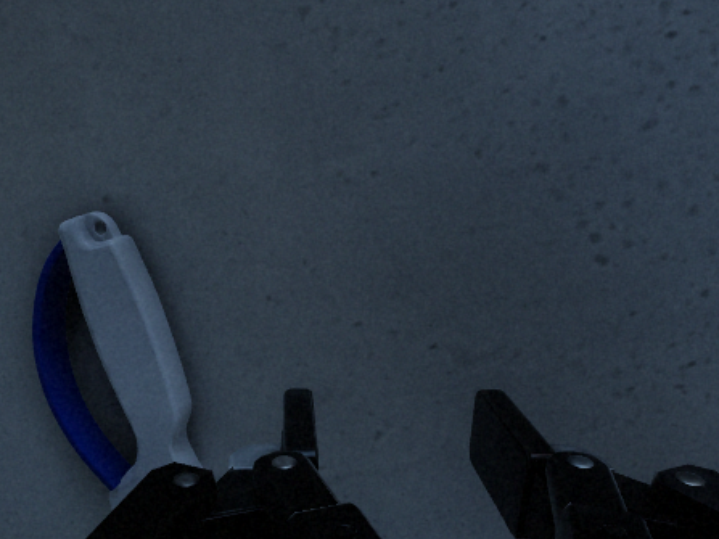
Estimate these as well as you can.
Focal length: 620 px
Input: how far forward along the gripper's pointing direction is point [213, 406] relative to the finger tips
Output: 4.0 in
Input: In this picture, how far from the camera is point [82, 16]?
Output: 9.3 in
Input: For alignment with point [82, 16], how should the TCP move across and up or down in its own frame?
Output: Left by 4.1 in and up by 4.5 in
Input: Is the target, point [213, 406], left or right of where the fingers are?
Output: Left
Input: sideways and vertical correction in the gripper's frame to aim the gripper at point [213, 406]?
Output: Left by 2.4 in and down by 1.6 in
